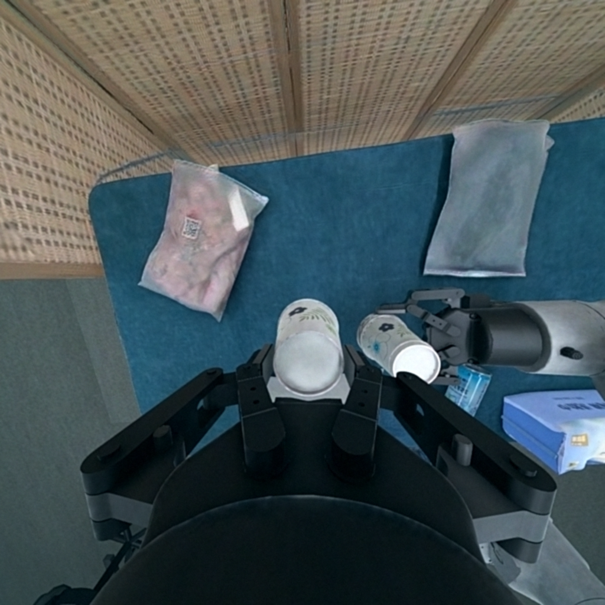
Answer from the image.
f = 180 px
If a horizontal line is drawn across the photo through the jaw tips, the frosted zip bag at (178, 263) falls above it.
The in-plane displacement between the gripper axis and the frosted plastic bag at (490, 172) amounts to 31 cm right and 24 cm up.
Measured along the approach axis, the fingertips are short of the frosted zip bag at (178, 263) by 20 cm.
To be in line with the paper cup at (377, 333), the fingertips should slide 9 cm right.
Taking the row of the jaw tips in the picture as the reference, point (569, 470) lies below it.
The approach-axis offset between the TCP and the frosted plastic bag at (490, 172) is 21 cm.
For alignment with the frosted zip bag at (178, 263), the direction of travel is left.
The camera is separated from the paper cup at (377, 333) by 24 cm.
